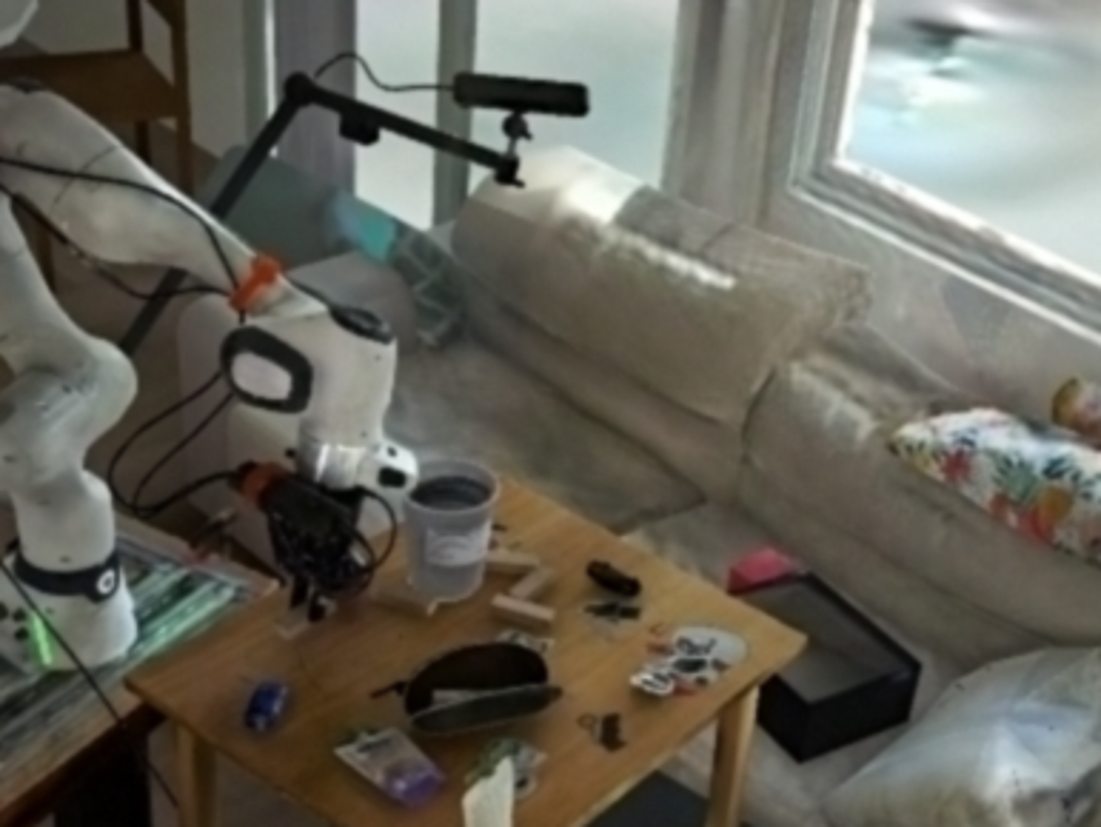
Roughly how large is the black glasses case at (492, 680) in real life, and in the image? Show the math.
Real span ≈ 16.5 cm
Endpoints: (402, 703), (547, 667)
Span in the image = √((547 − 402)² + (703 − 667)²) = 149 px
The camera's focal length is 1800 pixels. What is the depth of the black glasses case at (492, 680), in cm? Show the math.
Depth = focal length × real span / span in the image = 1800 × 16.5 / 149 = 199.3 cm
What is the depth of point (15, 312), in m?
2.017
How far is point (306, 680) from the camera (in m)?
1.989
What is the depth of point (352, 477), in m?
1.915
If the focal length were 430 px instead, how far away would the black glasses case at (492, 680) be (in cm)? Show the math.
Depth = focal length × real span / span in the image = 430 × 16.5 / 149 = 47.6 cm
